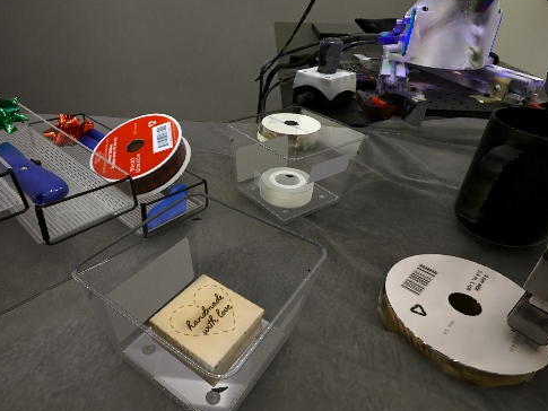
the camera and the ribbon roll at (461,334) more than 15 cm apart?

yep

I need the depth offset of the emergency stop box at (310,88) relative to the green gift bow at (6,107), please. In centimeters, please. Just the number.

25.0

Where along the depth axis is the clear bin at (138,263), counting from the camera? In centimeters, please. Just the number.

20.7

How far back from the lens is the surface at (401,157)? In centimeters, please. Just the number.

49.7

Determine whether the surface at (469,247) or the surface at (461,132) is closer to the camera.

surface at (469,247)

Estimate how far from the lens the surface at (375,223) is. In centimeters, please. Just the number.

36.3

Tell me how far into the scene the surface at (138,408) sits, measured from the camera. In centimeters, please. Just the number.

18.9

